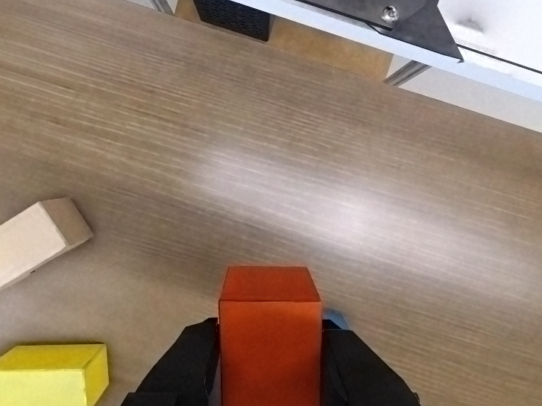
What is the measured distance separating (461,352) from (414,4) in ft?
0.747

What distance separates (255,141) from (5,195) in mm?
162

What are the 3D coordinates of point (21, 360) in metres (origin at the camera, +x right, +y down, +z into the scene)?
(-0.153, 0.096, 0.188)

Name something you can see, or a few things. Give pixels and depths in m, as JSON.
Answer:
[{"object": "red block", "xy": [272, 301], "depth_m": 0.089}, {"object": "long yellow block", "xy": [27, 381], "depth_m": 0.179}, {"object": "natural wood arch block", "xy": [45, 229], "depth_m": 0.170}]

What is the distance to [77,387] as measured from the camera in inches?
7.11

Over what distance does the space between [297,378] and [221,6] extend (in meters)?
0.674

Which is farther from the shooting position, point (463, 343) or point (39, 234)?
point (463, 343)

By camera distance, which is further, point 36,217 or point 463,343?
point 463,343

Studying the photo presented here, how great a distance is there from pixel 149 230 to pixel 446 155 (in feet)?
0.636

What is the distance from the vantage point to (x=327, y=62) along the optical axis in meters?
0.725

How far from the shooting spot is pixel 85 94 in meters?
0.190

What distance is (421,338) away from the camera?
21.6cm

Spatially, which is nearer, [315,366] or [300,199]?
[315,366]

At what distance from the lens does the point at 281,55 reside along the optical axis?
0.633 ft

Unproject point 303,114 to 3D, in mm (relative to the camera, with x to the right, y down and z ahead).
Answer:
(20, -55, 197)

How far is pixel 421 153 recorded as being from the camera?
7.98 inches

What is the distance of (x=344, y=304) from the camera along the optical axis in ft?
0.693

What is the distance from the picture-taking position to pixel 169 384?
7.4 cm
